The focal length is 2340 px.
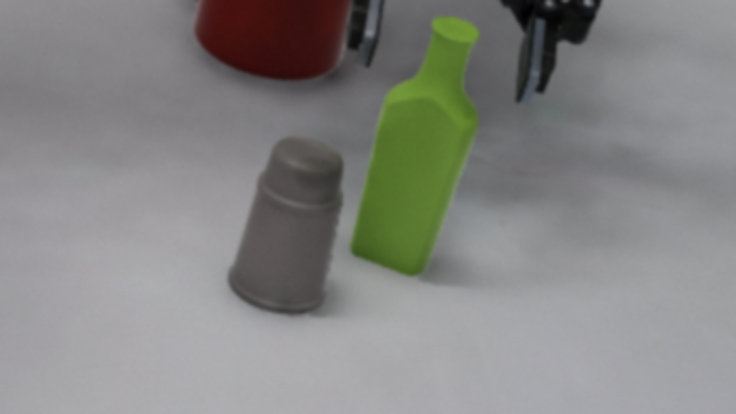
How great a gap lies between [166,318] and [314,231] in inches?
2.88

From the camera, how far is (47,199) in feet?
3.466

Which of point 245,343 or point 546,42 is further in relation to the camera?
point 546,42

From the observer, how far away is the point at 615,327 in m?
1.072

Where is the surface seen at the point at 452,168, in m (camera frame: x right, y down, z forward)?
(0.038, -0.017, 1.038)

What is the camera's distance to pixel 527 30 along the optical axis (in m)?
1.067

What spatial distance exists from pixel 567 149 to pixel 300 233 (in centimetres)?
26.4

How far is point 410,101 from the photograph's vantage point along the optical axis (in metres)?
1.029

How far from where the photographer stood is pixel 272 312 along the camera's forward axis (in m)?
1.014

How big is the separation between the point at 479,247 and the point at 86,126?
0.646 ft

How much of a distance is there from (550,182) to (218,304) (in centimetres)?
24.0

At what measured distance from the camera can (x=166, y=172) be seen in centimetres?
110.4

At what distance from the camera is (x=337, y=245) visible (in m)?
1.080

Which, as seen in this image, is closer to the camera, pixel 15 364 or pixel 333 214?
pixel 15 364

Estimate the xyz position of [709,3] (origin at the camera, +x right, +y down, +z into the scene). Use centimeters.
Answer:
(21.2, -12.6, 145.0)

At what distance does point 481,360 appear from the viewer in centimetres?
102.0

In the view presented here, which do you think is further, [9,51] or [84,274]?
[9,51]
